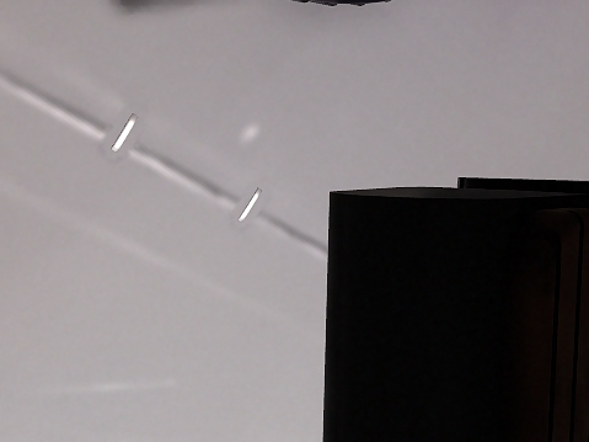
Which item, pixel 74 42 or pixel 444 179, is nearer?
pixel 74 42

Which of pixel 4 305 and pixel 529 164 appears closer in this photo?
pixel 4 305

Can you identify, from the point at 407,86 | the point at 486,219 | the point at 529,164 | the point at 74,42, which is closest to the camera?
the point at 486,219

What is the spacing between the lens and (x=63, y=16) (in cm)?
18.3

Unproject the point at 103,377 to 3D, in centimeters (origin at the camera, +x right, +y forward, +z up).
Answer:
(-5.3, 21.6, -4.3)

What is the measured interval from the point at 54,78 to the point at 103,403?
0.09 m

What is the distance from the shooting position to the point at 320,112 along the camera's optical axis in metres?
0.21

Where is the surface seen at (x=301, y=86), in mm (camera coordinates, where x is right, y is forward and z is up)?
(2, 208, 36)

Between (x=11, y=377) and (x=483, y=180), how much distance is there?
0.567 feet

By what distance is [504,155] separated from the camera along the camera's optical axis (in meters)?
0.24

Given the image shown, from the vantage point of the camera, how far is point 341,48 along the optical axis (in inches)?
8.21

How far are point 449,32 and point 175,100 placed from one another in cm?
8.0

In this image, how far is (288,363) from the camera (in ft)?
0.77

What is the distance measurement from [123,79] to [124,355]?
76 mm

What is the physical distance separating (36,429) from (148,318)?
1.68 inches

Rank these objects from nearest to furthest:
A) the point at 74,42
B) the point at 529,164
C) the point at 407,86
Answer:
the point at 74,42 < the point at 407,86 < the point at 529,164

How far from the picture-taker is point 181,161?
0.20 m

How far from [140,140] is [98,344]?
2.25 inches

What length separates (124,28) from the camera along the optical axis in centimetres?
18.9

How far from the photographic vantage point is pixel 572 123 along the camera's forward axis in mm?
242

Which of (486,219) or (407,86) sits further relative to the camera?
(407,86)

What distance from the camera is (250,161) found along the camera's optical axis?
210 millimetres

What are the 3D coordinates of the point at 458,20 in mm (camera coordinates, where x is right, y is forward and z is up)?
(46, 217, 56)
